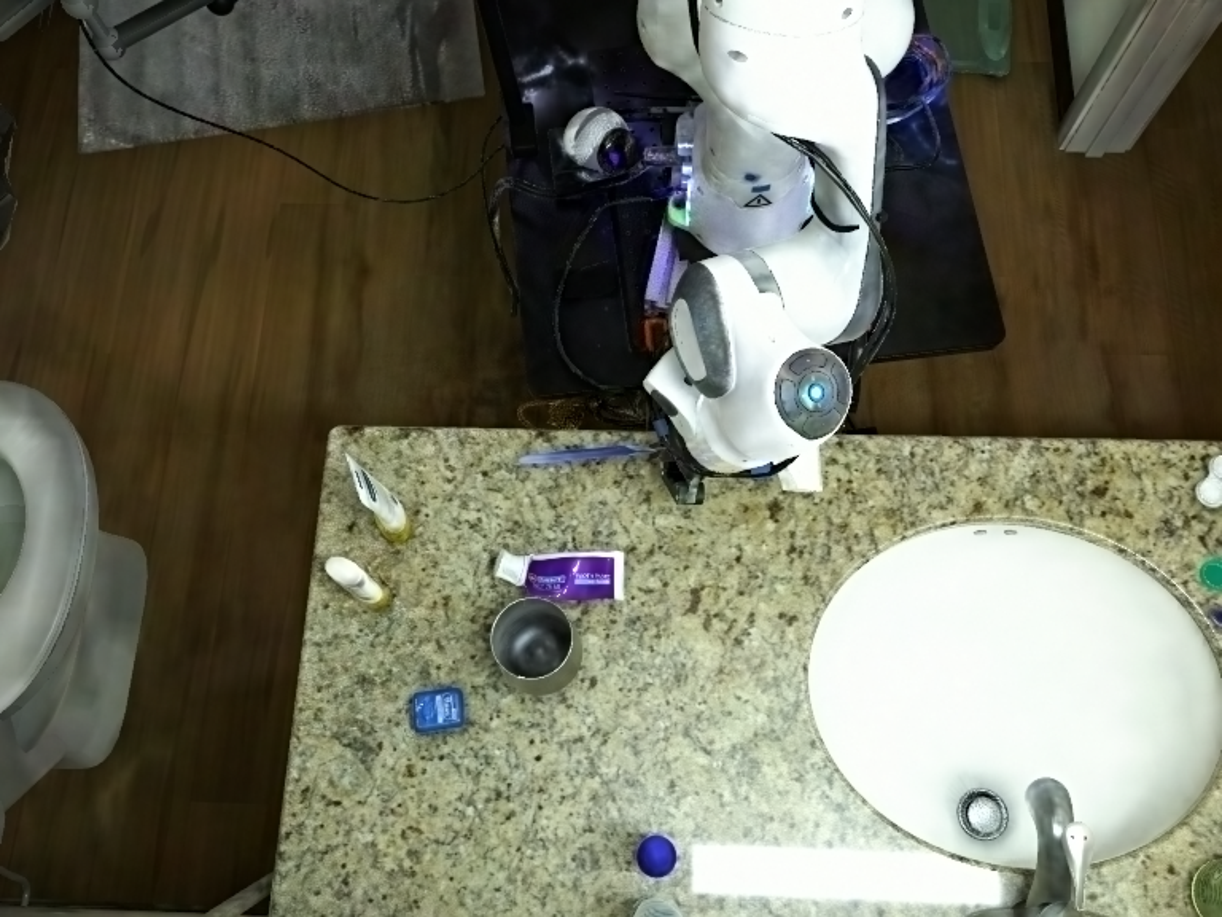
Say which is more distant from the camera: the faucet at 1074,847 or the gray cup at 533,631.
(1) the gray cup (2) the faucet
1
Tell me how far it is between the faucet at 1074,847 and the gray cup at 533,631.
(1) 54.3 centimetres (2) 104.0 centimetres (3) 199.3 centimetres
1
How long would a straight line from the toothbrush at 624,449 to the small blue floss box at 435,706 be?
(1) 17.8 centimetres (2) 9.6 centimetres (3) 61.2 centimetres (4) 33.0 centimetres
4
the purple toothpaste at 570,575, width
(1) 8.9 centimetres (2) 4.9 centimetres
2
